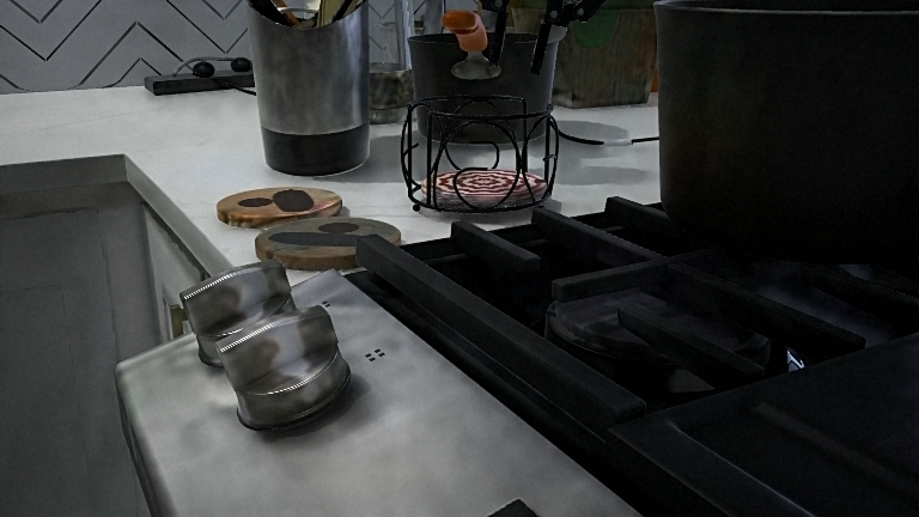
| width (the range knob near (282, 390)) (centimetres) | 5 |
